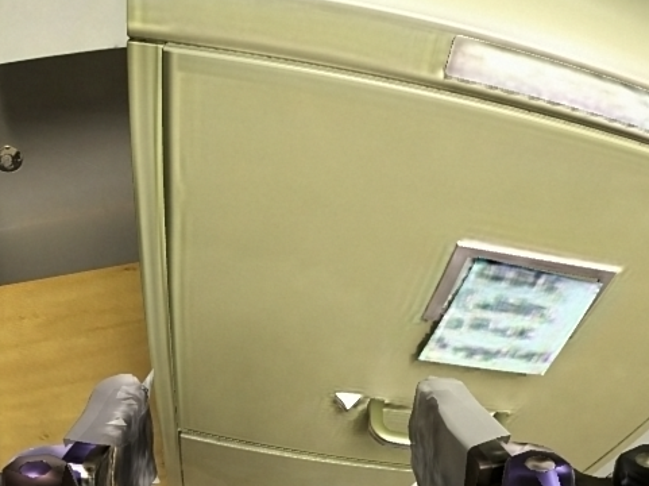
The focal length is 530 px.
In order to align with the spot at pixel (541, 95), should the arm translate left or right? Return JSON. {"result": "right"}
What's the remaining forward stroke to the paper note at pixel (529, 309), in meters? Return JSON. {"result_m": 0.108}
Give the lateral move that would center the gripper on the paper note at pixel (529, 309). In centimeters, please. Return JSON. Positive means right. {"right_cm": 12.6}
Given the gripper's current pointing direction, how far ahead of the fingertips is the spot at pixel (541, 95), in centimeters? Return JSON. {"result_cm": 4.9}
